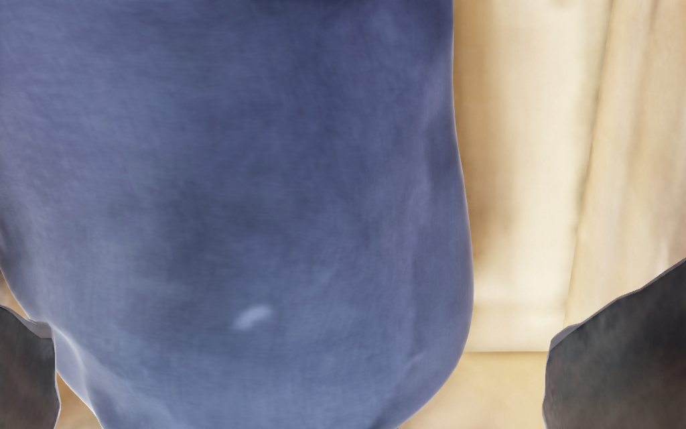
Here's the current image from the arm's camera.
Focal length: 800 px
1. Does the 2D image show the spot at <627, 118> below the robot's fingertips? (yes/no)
No.
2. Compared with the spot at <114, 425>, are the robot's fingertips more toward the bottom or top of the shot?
The robot's fingertips are closer to the top edge than the spot at <114, 425>.
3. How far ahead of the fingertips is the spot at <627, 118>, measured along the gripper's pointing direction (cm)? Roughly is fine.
Close to 5 cm.
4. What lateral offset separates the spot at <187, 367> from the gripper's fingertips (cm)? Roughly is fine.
Something like 2 cm to the left.
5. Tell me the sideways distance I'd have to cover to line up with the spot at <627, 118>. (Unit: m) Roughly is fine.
Maybe 0.05 m to the right.
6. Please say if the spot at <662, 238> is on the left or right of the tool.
The spot at <662, 238>? right.
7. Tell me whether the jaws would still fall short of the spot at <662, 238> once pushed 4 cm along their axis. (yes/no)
no
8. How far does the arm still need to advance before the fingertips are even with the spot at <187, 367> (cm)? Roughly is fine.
Around 2 cm forward.
